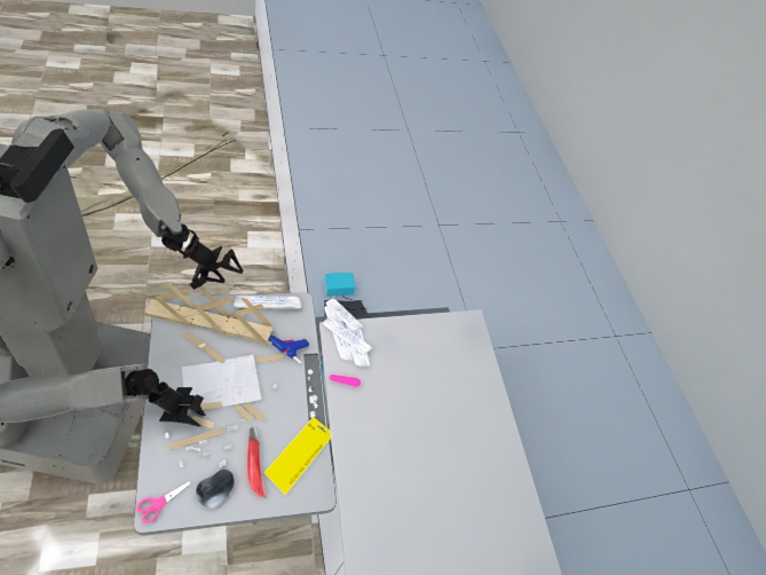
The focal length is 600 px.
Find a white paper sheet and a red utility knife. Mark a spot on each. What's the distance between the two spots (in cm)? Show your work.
White paper sheet: at (242, 387), depth ~ 177.0 cm
Red utility knife: at (252, 458), depth ~ 164.0 cm
Difference across the image ~ 17.6 cm
Depth difference = 177.0 - 164.0 = 13.0 cm
Distance = sqrt(difference across the image**2 + depth difference**2) = sqrt(17.6**2 + 13.0**2) = 21.9 cm
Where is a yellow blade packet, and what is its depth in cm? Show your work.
Pixel: (292, 458)
Edges: (274, 483), (325, 426)
Apparent size = sqrt((325 - 274)**2 + (483 - 426)**2) = 76 px
Physical size ~ 20.7 cm
Depth = focal length * physical size / apparent size = 600 * 20.7 / 76 = 163.4 cm
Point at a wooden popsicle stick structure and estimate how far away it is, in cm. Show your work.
Pixel: (173, 313)
Edges: (155, 296), (271, 324)
Apparent size = sqrt((271 - 155)**2 + (324 - 296)**2) = 119 px
Physical size ~ 37.4 cm
Depth = focal length * physical size / apparent size = 600 * 37.4 / 119 = 188.6 cm
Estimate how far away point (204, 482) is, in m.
1.560
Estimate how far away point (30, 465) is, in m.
1.986
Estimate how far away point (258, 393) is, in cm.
176.8
